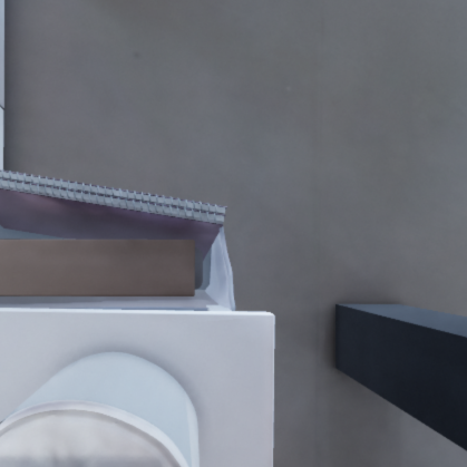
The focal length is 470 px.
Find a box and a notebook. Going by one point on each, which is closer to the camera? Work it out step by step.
Box: pixel (148, 274), depth: about 49.3 cm
Notebook: pixel (90, 220), depth: about 55.7 cm
Comparison: 49.3 < 55.7
Closer to the camera: box
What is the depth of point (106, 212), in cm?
51.3
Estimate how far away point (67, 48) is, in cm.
104.7
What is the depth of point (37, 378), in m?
0.278
